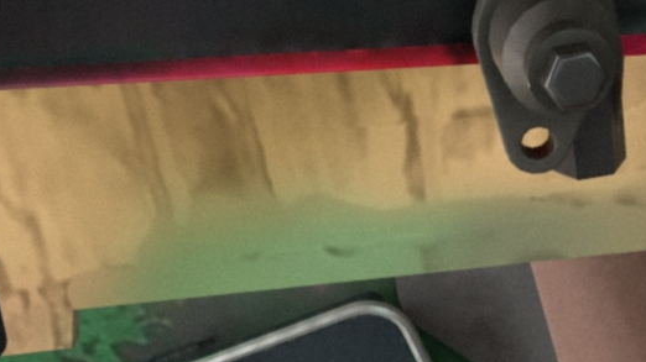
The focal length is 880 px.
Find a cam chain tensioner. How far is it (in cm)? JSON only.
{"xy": [545, 15], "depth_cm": 11.2}
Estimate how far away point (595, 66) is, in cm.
10.5
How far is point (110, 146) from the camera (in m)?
0.295
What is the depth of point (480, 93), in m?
0.290
